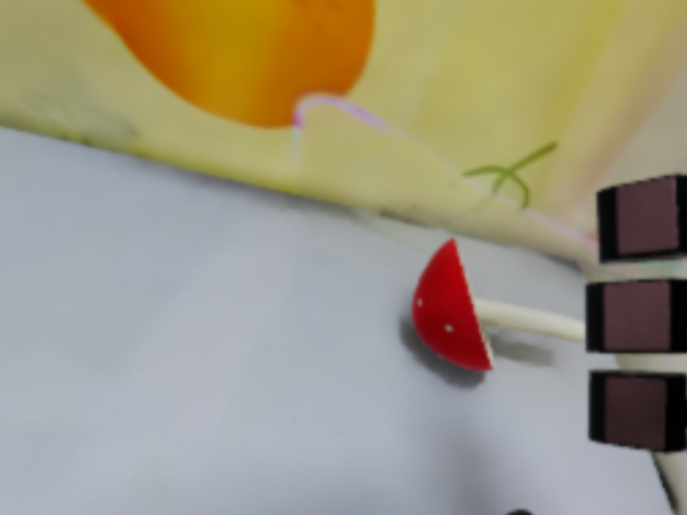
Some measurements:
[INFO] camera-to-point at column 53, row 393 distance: 24.5 cm
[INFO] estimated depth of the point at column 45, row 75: 35.8 cm
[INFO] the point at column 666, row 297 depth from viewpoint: 11.0 cm
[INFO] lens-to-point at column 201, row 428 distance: 23.8 cm
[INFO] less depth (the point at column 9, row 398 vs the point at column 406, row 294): The point at column 9, row 398
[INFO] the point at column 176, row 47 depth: 30.7 cm
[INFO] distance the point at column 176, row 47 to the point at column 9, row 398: 21.6 cm
